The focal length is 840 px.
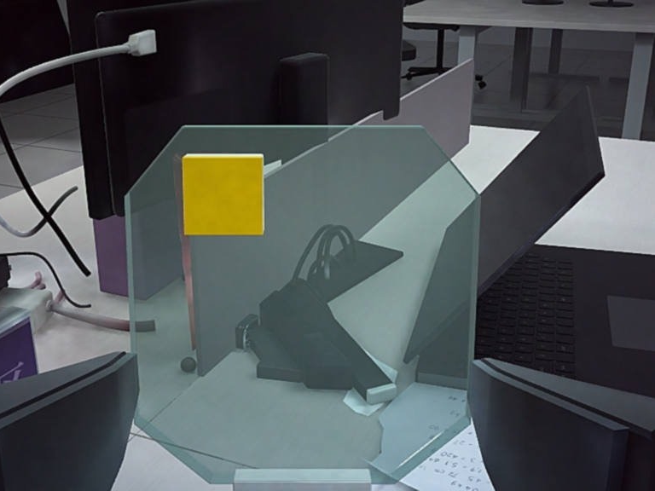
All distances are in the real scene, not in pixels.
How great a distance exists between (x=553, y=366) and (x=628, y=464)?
698 millimetres

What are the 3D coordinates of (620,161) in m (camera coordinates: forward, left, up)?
(1.484, -0.510, 0.146)

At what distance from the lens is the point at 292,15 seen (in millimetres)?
931

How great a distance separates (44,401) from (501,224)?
2.432ft

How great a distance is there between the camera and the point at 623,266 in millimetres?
1008

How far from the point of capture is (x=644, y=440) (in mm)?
110

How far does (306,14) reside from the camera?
3.118 ft

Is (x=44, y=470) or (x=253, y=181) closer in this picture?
(x=44, y=470)

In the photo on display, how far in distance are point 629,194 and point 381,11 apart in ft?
1.671

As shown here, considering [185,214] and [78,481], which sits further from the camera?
[185,214]

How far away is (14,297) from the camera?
880mm

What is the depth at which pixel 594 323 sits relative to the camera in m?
0.869

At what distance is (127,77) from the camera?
751 mm

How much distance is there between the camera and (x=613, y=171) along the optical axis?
4.679 ft

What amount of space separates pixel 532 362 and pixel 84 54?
1.603 feet

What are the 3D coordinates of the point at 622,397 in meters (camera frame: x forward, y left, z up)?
(0.133, -0.046, -0.024)

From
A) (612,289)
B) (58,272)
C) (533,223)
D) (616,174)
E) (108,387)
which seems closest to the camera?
(108,387)

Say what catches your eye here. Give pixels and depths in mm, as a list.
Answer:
- pane [238, 278]: 172 mm
